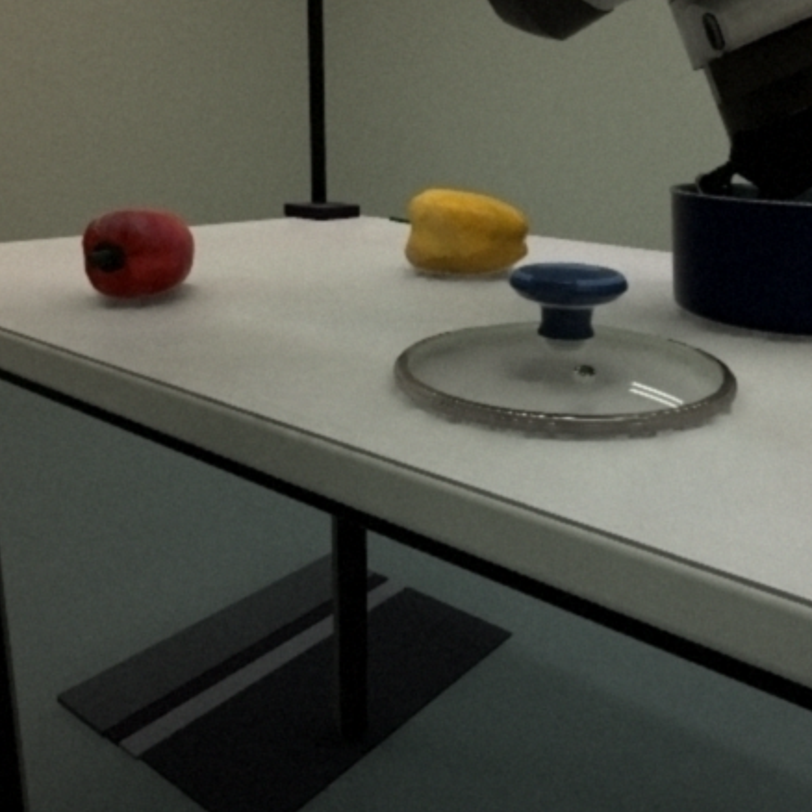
The photo places the yellow bell pepper located at x=436, y=243 at a depth of 67.4 centimeters.
The photo places the blue saucepan located at x=786, y=266 at a depth of 50.2 centimeters.
The photo places the clear glass lid located at x=527, y=371 at a depth of 37.5 centimeters.
The photo places the red bell pepper located at x=121, y=254 at a depth of 53.6 centimeters.
